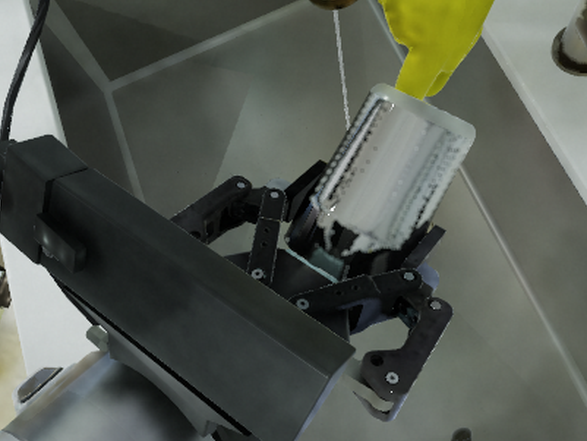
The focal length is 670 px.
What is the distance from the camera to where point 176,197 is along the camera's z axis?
862mm

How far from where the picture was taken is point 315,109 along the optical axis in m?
0.885

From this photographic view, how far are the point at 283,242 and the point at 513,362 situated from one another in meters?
0.286

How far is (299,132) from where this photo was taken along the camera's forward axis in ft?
2.877

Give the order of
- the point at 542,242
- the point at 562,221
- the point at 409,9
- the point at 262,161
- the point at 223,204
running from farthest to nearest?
the point at 262,161 → the point at 542,242 → the point at 562,221 → the point at 409,9 → the point at 223,204

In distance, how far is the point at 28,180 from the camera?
0.735 ft

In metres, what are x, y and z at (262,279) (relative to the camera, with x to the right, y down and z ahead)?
(-0.015, 0.027, 0.312)

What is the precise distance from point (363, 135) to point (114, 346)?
0.167 meters

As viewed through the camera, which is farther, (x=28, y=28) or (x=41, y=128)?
(x=28, y=28)

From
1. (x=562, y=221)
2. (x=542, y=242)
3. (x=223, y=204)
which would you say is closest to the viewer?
(x=223, y=204)

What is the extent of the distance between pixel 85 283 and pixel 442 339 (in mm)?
601

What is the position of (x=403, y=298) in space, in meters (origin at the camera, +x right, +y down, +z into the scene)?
(0.051, 0.037, 0.329)

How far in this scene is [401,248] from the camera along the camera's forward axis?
346mm

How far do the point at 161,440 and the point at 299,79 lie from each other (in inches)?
28.55

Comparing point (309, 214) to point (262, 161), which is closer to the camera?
point (309, 214)

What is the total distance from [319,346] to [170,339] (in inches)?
1.96

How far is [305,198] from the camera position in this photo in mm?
366

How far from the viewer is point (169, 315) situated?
20.9cm

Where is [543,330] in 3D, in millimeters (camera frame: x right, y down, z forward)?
(263, 117, 753)

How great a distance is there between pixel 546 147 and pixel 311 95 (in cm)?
36.2

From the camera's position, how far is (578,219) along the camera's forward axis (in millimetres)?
597

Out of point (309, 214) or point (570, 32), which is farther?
point (570, 32)

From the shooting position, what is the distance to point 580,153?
0.571m
